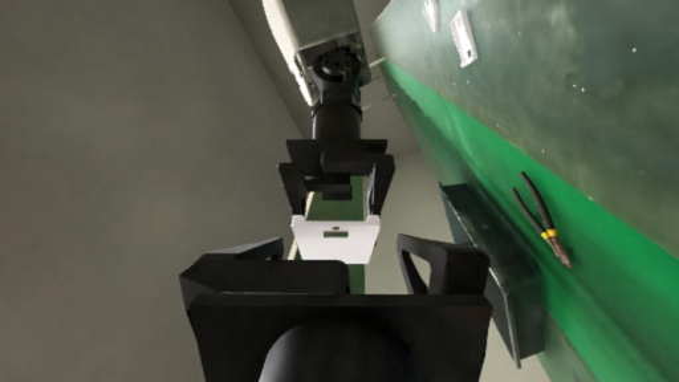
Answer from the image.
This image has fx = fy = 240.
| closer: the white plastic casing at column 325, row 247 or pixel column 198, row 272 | pixel column 198, row 272 |
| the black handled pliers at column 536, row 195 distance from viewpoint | 37.9 cm |
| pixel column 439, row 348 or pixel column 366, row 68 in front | pixel column 439, row 348 |
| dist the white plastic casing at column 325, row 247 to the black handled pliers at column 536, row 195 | 36.9 cm |
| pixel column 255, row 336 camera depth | 8.4 cm |
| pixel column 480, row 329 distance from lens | 8.2 cm |
